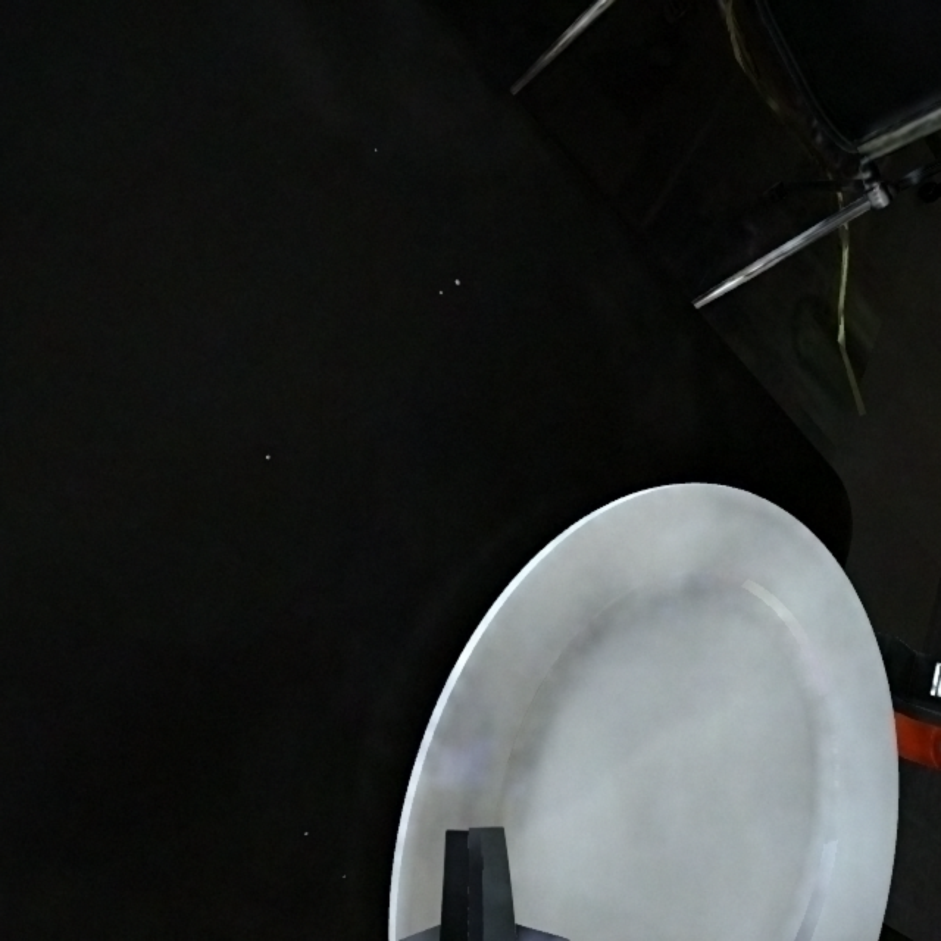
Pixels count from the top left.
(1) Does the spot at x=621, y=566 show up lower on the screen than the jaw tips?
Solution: Nope
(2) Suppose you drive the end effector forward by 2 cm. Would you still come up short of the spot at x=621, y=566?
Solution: Yep
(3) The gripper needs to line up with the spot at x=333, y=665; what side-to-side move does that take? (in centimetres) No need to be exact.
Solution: Left by 3 cm
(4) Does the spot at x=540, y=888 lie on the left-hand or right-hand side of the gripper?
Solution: Right
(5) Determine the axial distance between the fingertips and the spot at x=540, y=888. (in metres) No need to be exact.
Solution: 0.03 m
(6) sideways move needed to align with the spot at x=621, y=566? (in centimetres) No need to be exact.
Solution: Right by 4 cm
